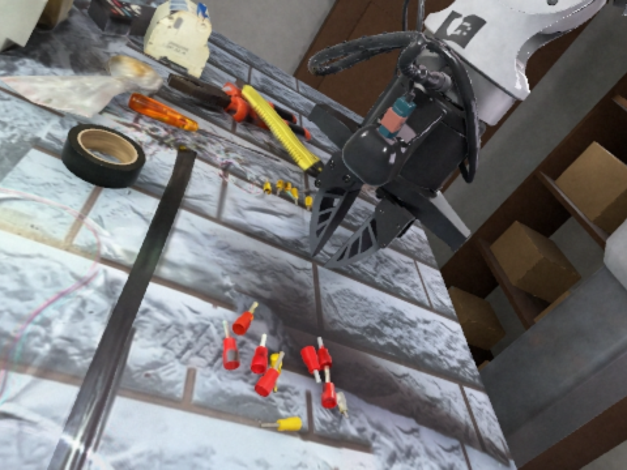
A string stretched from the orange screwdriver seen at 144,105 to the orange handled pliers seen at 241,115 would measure 13.4 cm.
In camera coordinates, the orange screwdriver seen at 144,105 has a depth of 47.1 cm.
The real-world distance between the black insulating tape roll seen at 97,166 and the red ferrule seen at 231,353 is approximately 17.5 cm.
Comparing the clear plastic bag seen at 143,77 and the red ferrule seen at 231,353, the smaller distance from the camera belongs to the red ferrule.
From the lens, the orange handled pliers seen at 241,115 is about 57.9 cm away.
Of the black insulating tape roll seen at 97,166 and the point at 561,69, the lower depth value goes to the black insulating tape roll seen at 97,166.
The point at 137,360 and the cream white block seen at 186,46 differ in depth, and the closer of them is the point at 137,360.
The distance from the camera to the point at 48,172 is 35.3 cm.
